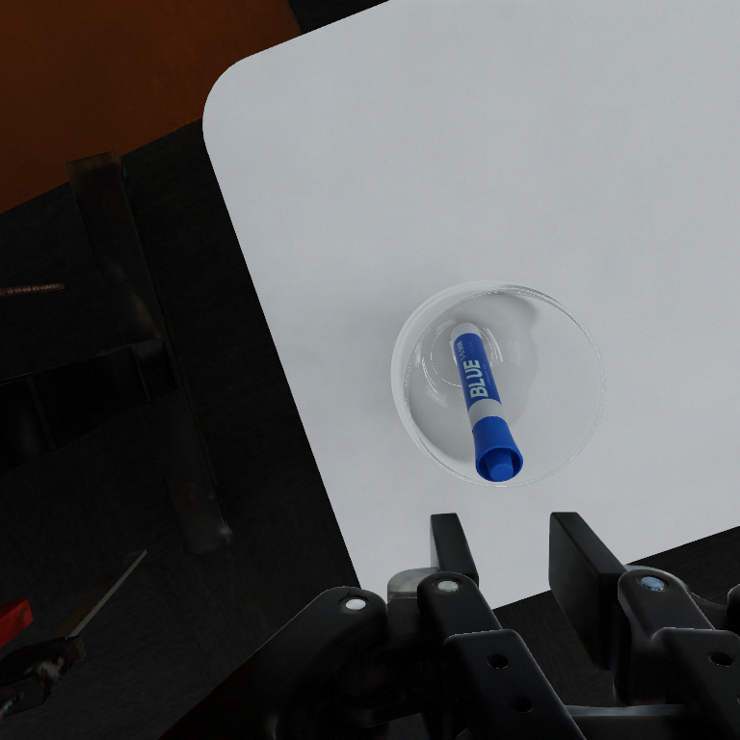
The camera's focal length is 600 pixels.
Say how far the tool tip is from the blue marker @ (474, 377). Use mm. 133 millimetres
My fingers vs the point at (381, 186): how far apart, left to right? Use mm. left: 31 millimetres
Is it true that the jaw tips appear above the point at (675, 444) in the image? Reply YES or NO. NO
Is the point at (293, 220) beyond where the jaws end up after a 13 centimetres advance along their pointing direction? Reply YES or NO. YES
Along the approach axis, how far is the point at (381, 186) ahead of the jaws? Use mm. 200 millimetres
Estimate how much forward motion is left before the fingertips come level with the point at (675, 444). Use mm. 200 millimetres
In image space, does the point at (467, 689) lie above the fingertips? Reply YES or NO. NO
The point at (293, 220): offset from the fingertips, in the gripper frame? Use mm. left: 81 millimetres, up: 103 millimetres, forward: 199 millimetres
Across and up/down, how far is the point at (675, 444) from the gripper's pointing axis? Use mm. right: 148 millimetres, down: 29 millimetres
